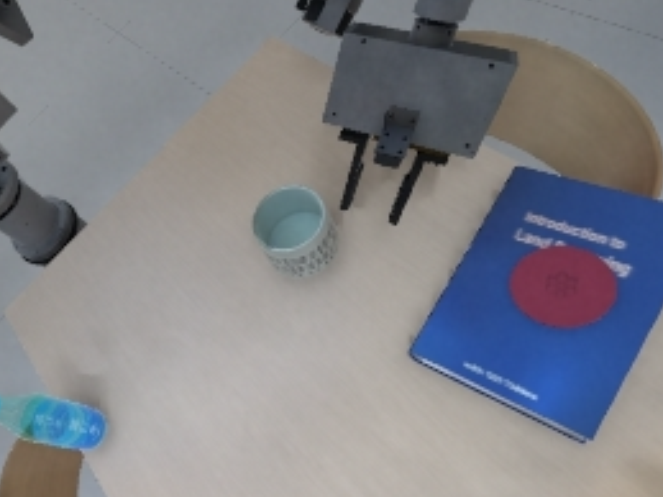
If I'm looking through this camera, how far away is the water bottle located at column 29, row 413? about 50.6 cm
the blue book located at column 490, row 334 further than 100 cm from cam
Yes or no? no
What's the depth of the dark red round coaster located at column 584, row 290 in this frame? about 59.6 cm
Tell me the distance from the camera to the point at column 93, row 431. about 61.2 cm
